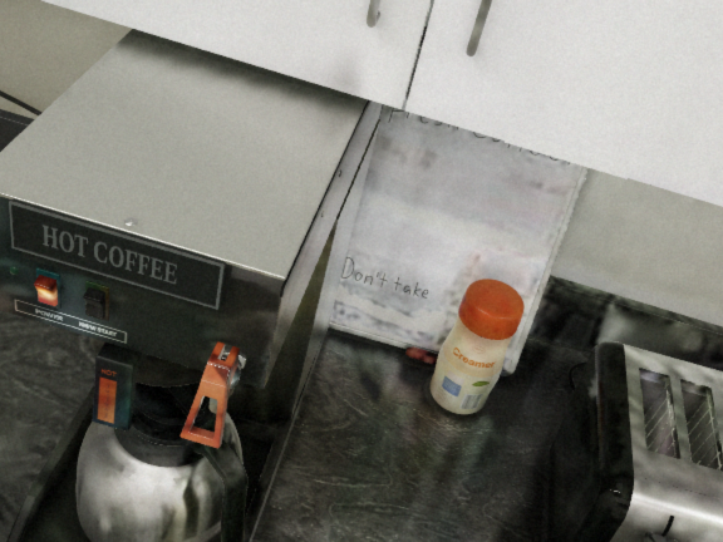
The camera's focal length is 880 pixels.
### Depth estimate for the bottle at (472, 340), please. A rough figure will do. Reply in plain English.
Approximately 41 inches.

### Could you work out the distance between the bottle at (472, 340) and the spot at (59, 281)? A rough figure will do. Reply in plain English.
Around 22 inches, point to point.

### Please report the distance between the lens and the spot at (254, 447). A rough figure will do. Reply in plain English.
It's 39 inches away.

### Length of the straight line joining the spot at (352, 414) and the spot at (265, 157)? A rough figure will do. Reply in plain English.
Just about 19 inches.

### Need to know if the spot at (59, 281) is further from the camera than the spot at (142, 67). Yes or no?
No

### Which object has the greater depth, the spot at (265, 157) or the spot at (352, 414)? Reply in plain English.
It's the spot at (352, 414).

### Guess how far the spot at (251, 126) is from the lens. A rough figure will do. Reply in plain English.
Close to 27 inches.

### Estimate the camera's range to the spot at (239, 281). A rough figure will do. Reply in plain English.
23 inches or so.

